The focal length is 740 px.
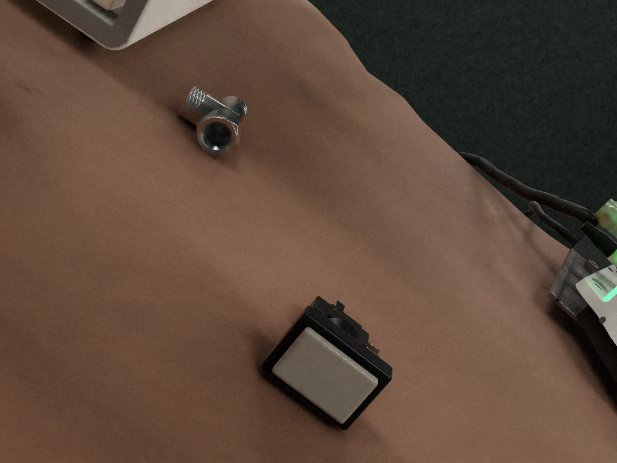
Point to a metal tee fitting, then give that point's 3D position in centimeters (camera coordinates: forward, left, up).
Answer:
[225,132], at (46.0, 5.1, 6.1)

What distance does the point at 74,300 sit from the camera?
0.287 metres

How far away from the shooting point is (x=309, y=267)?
416mm

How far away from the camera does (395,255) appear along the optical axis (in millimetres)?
499

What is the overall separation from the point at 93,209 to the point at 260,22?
42.0 cm

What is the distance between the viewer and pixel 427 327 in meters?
0.448

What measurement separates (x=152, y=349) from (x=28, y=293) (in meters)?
0.051

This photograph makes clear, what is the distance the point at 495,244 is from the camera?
647 mm

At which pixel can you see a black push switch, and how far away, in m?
(313,343), 0.307 m

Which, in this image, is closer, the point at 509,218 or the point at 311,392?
the point at 311,392

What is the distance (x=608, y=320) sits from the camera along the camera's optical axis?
1.767 feet

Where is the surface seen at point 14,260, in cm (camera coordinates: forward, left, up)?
(28.3, 11.1, -1.1)

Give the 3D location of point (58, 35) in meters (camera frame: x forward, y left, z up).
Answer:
(0.444, 0.149, 0.117)

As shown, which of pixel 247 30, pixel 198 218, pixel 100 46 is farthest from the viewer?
pixel 247 30

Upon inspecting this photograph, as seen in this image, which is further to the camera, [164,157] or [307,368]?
[164,157]

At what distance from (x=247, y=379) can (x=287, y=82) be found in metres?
0.375

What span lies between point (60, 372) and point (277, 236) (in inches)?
7.21

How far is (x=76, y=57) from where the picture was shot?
438mm

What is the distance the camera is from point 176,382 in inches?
11.26
